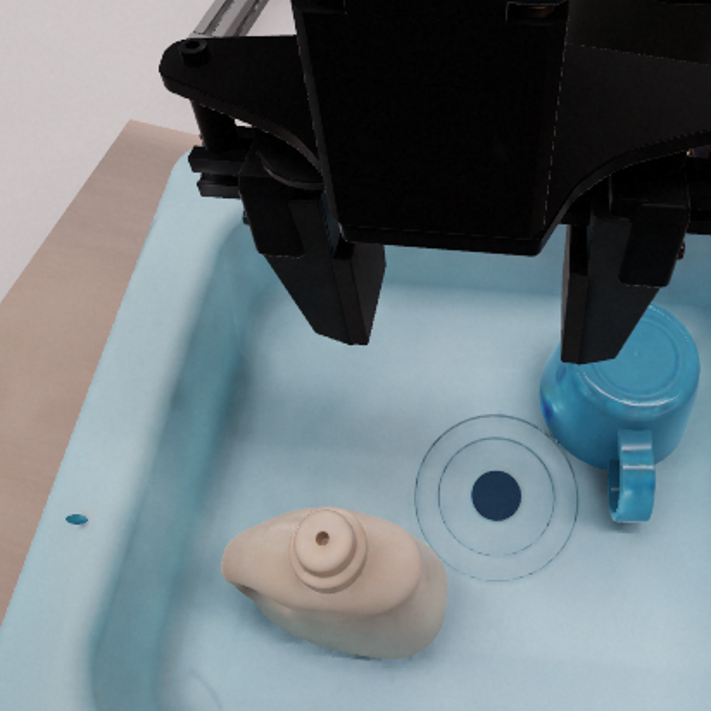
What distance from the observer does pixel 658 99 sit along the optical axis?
0.364 feet

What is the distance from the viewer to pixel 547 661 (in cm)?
25.9

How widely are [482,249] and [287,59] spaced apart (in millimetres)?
51

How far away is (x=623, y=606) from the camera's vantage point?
26.3 cm

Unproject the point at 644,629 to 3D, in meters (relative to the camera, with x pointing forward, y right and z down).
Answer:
(0.259, 0.096, 0.089)

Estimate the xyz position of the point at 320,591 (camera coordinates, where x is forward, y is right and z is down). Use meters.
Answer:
(0.198, -0.007, 0.055)

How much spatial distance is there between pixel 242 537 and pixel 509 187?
6.11 inches

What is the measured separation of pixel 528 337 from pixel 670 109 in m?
0.200

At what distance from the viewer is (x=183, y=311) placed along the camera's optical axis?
259mm

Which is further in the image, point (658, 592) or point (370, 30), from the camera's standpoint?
point (658, 592)

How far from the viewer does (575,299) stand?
142 millimetres

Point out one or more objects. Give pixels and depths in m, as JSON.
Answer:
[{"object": "detergent bottle", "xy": [321, 566], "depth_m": 0.188}, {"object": "blue cup", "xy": [639, 385], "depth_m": 0.250}]

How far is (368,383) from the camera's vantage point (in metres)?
0.306

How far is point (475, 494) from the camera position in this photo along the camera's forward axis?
306 mm

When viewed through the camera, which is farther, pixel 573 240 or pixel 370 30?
pixel 573 240

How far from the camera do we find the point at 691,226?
130mm

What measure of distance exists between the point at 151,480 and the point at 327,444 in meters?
0.074
